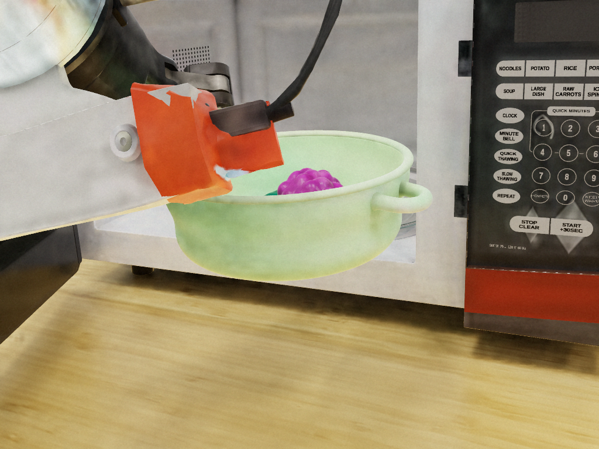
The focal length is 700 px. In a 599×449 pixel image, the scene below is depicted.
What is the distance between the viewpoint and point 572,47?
1.393 ft

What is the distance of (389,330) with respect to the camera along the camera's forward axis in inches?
22.18

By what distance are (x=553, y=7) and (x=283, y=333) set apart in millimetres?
310

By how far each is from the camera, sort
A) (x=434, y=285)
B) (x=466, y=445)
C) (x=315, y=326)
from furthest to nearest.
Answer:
(x=315, y=326) → (x=434, y=285) → (x=466, y=445)

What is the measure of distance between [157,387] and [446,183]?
0.254 meters

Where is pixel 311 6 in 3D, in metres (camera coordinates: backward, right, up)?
(-0.824, 0.014, 0.256)

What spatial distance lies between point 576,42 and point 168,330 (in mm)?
375

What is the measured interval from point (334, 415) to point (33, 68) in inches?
11.49

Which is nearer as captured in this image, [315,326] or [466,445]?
[466,445]

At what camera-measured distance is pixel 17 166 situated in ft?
0.846

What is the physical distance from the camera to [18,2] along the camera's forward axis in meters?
0.240

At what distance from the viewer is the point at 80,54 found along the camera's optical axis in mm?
280

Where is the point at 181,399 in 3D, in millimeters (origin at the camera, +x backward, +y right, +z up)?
(-484, -81, -121)

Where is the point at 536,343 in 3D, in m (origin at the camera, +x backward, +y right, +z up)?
(-0.531, 0.179, -0.090)

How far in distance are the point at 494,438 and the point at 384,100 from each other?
48.8 cm

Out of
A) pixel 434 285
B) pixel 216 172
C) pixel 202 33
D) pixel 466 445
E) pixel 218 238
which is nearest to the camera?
pixel 216 172

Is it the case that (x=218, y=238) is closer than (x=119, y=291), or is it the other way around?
(x=218, y=238)

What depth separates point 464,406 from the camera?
0.459 meters

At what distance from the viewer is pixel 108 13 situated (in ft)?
0.941

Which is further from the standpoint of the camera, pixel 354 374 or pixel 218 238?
pixel 354 374

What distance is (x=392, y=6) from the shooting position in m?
0.786

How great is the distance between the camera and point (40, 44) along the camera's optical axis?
259 mm

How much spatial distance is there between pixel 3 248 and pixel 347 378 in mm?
279
